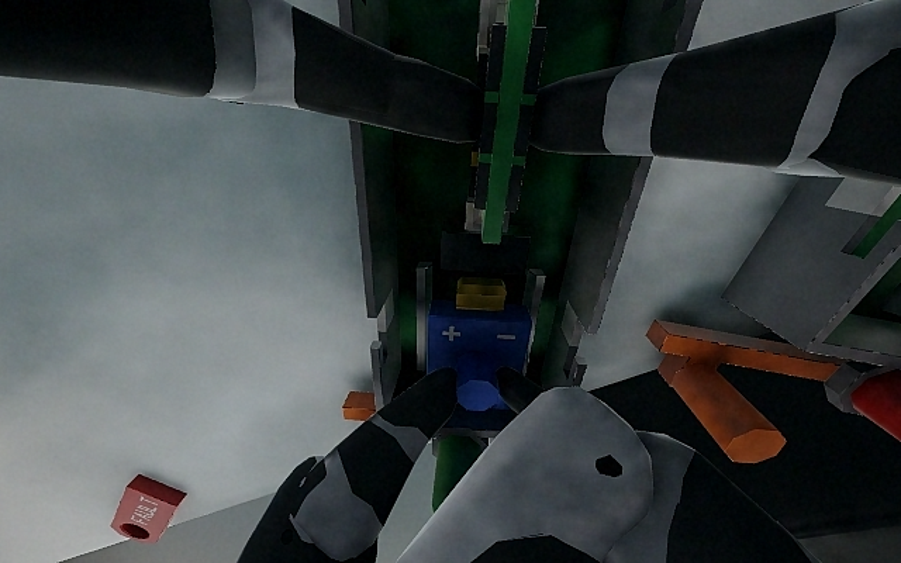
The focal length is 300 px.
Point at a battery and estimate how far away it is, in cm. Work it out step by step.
Location: (484, 324)
Endpoints: (475, 410), (483, 277)
Span in pixels = √((483 - 475)² + (410 - 277)²) = 133 px
Real span ≈ 4.2 cm
Distance = focal length × real span / span in pixels = 300 × 4.2 / 133 = 9.5 cm
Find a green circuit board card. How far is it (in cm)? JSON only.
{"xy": [493, 189], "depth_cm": 5.9}
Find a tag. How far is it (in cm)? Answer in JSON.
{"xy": [156, 505], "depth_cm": 19.5}
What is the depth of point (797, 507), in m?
0.190
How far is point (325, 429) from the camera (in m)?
0.163
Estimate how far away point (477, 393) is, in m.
0.091
